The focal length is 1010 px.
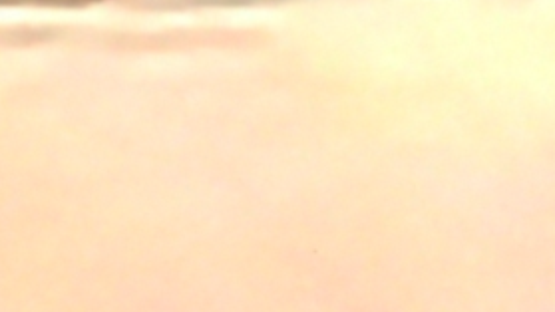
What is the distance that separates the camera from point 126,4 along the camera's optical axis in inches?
11.07

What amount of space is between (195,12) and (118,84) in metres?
0.028

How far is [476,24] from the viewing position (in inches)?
10.73

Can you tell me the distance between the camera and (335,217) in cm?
26.2

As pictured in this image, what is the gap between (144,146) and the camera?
10.66 inches

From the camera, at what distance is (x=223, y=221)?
0.264m

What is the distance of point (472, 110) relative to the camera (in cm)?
26.7

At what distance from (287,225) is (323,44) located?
0.050 meters

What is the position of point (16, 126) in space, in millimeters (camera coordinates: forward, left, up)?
(275, 67, 8)

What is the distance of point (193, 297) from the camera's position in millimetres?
260

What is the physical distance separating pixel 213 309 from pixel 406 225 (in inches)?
2.08

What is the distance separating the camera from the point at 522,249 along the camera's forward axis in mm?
256

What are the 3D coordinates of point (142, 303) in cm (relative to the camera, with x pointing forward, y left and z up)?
(26.1, 3.3, -3.7)

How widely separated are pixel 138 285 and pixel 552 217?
0.107 m

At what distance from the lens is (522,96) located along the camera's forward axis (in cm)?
26.7

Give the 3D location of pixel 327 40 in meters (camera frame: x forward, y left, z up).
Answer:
(0.275, -0.013, 0.031)
